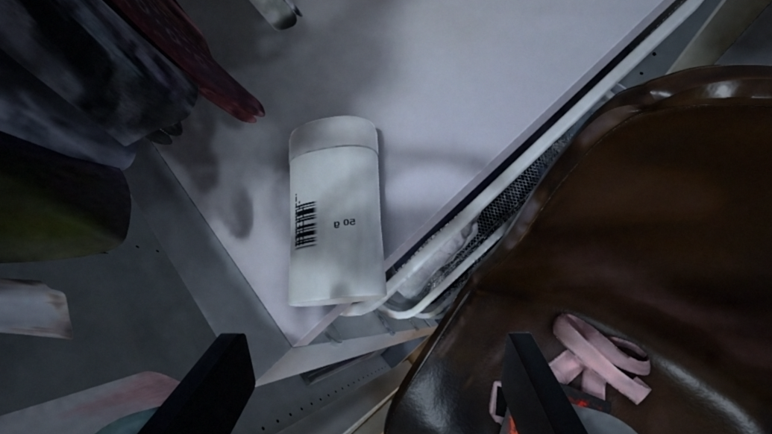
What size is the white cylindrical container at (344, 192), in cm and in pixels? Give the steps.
Physical span ≈ 11.3 cm
Edge pixels: (326, 117), (337, 304)
Span in pixels = sqrt((337 - 326)^2 + (304 - 117)^2) = 187 px
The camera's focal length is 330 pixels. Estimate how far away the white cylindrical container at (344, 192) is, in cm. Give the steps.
Distance from the camera = focal length * physical span / span in pixels = 330 * 11.3 / 187 = 19.9 cm
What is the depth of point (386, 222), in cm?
21.5
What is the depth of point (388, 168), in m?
0.223
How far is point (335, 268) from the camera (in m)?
0.179
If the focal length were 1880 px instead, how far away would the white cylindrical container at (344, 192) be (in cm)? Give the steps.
Distance from the camera = focal length * physical span / span in pixels = 1880 * 11.3 / 187 = 113.6 cm
